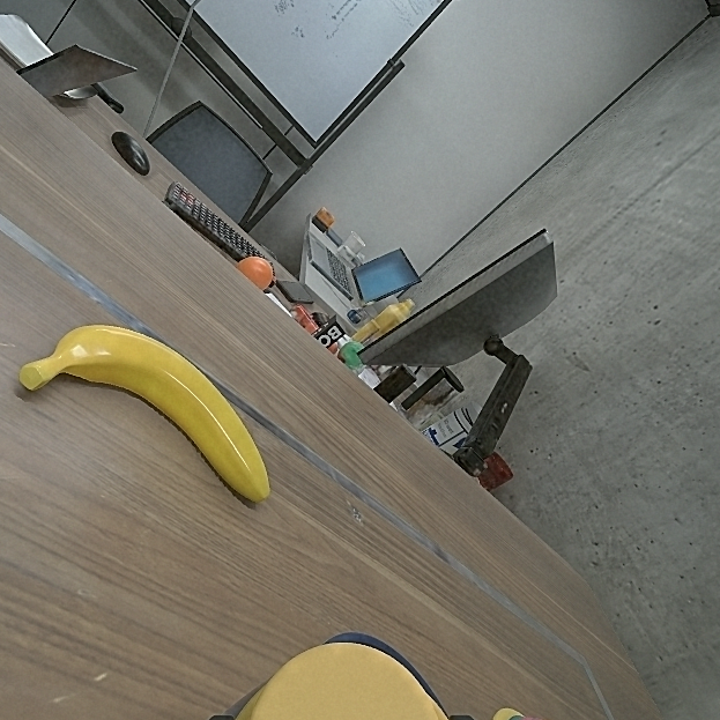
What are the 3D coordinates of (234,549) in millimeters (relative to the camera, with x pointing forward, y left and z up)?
(314, 77, -116)

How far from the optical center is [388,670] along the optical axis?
0.096 metres

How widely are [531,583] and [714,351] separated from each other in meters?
0.720

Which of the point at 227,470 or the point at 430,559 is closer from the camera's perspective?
the point at 227,470

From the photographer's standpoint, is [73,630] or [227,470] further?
[227,470]

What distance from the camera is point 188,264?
1.791 feet

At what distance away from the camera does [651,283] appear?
1.381 m

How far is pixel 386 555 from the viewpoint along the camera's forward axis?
455 mm

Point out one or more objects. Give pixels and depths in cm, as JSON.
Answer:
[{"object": "silver laptop", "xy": [377, 283], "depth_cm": 184.1}, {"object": "yellow toy banana", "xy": [166, 378], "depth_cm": 33.1}]

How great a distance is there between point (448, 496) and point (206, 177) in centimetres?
154.3

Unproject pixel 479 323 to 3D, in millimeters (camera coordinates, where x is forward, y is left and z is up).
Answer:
(985, -222, 69)

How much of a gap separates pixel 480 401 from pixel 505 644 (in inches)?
42.27

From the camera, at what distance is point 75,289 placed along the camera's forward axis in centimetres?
36.5

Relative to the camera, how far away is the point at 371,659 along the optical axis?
9.7 centimetres

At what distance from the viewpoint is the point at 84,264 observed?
395 mm

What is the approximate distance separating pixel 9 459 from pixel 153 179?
3.449ft

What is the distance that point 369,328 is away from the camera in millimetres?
1455

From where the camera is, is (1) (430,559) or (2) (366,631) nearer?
(2) (366,631)
